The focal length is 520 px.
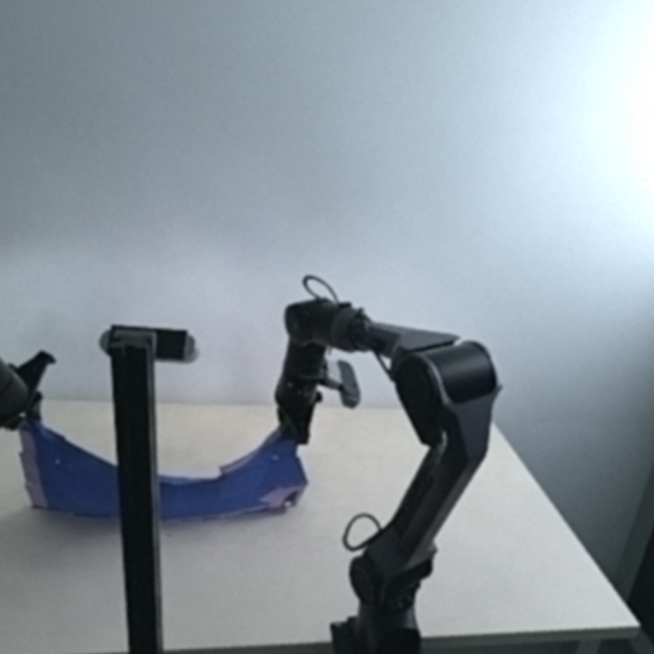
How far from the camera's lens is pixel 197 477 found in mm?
1083

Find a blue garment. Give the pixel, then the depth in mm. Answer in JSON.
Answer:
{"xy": [244, 485], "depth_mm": 911}

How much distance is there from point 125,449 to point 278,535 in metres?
0.529

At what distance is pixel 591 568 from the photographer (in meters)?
0.895

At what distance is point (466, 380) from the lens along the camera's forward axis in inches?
19.68

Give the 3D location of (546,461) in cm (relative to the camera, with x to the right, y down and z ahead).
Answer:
(66.5, 41.0, 151.7)

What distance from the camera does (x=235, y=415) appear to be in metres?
1.331

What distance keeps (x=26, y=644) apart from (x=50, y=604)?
2.50 inches

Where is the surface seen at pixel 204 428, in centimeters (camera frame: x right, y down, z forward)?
(-28.2, 24.5, 126.0)

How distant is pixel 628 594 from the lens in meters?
1.664

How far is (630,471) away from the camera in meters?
1.554

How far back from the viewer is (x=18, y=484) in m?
1.032

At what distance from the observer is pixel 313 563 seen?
2.880 feet

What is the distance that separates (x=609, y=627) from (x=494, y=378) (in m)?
0.561

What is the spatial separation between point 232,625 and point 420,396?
0.504m
